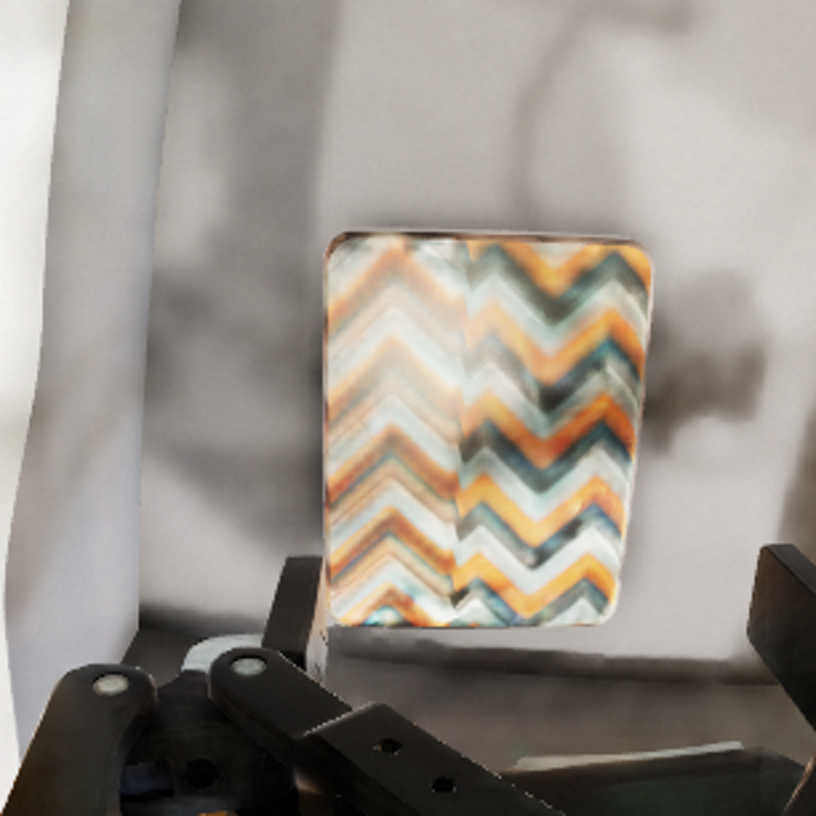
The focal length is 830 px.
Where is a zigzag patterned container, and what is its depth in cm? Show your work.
Pixel: (505, 454)
Opposite edges: (322, 428), (640, 428)
Apparent size = 640 - 322 = 318 px
Real size ≈ 8.0 cm
Distance from the camera = focal length * real size / apparent size = 830 * 8.0 / 318 = 20.9 cm
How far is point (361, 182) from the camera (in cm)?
20.3
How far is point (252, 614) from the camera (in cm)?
23.6
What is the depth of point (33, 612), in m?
0.149
